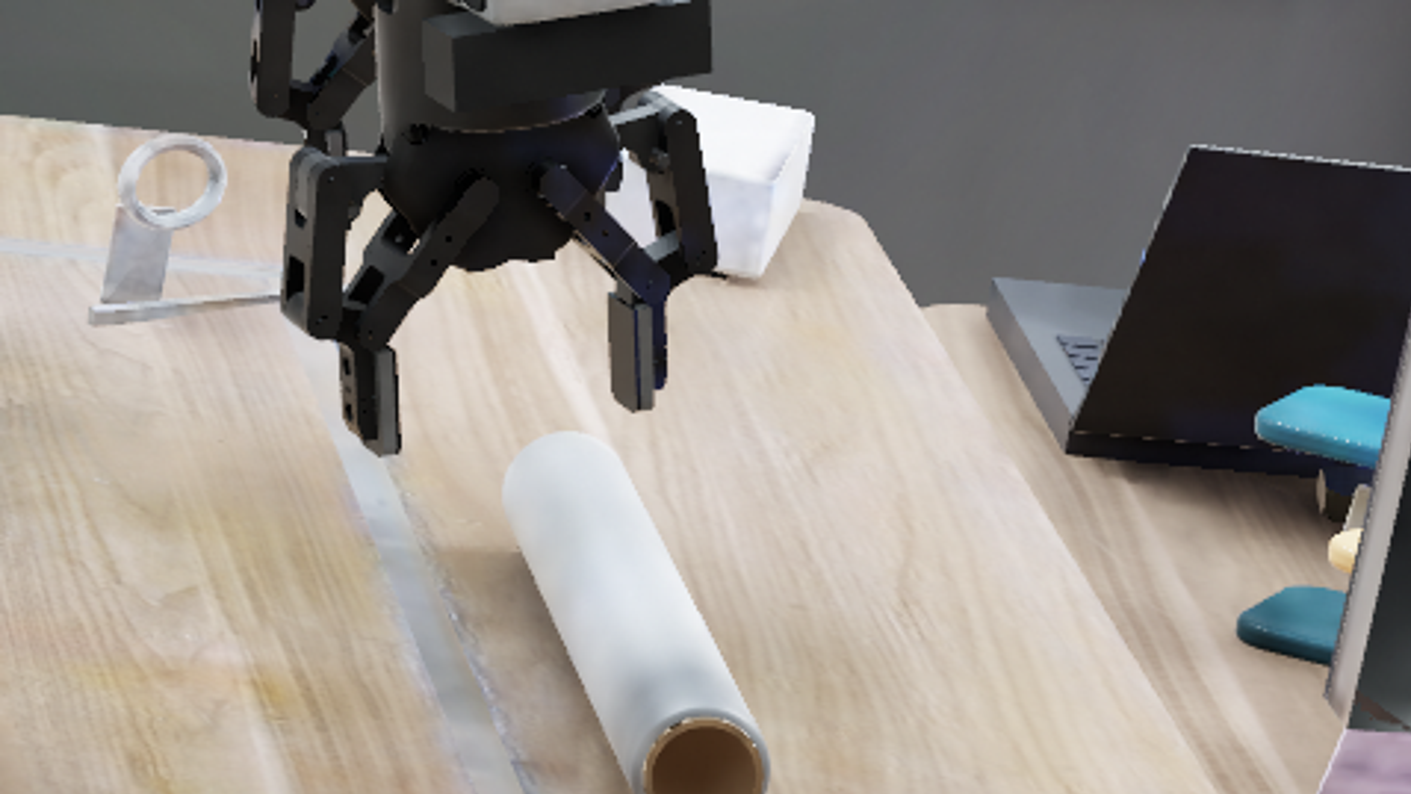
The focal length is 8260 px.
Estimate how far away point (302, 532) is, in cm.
301.5
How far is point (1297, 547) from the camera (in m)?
3.344
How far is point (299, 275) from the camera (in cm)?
271.9
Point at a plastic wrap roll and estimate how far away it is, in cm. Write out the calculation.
Location: (698, 760)
Endpoints: (575, 664), (694, 605)
Size in pixels = √((694 - 575)² + (664 - 605)²) = 133 px
Real size ≈ 4.6 cm
Distance = focal length · real size / size in pixels = 8260 · 4.6 / 133 = 285.7 cm
